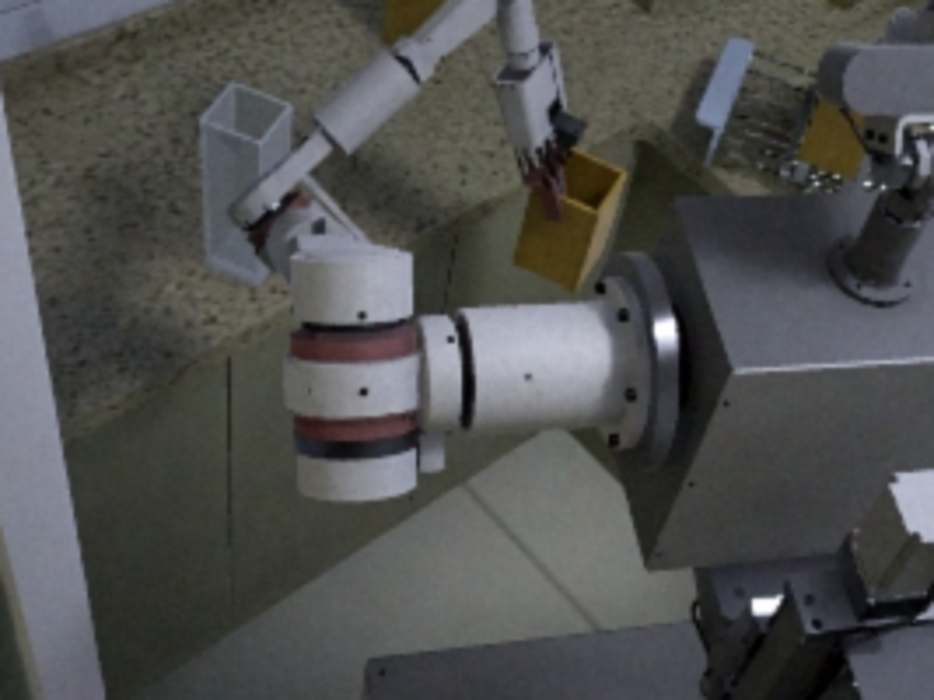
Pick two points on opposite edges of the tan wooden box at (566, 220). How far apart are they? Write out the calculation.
Real size ≈ 15.7 cm
Endpoints: (541, 276), (595, 157)
Apparent size = √((595 - 541)² + (276 - 157)²) = 131 px
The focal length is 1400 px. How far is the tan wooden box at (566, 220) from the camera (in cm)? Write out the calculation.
Distance from the camera = focal length · real size / apparent size = 1400 · 15.7 / 131 = 167.8 cm
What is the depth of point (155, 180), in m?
1.73
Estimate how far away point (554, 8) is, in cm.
210.6
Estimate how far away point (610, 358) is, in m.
1.00
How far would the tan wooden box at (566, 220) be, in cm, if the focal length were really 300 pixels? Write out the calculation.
Distance from the camera = focal length · real size / apparent size = 300 · 15.7 / 131 = 36.0 cm
